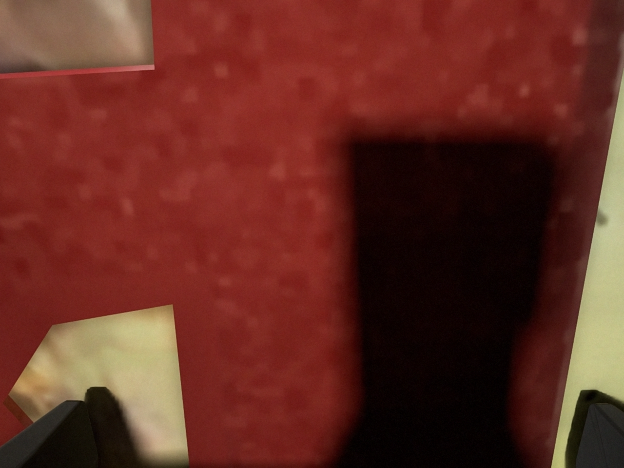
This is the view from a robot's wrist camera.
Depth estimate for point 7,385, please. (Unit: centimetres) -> 10.7cm
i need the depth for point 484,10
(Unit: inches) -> 3.1in
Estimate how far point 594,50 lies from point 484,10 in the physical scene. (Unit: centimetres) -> 1.4cm
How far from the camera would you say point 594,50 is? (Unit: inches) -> 3.2in
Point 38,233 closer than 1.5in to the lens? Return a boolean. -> false
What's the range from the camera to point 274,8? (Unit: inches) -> 3.1in
